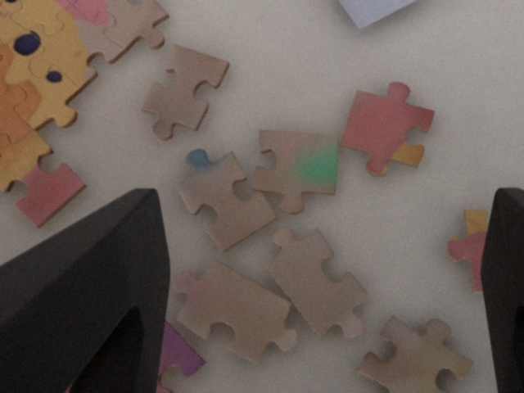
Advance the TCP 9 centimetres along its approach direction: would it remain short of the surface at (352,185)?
no

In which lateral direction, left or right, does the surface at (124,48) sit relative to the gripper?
left

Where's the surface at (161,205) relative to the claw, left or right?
left

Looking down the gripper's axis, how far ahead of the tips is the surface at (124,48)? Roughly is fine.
9 centimetres

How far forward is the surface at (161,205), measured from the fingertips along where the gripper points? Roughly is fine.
6 centimetres

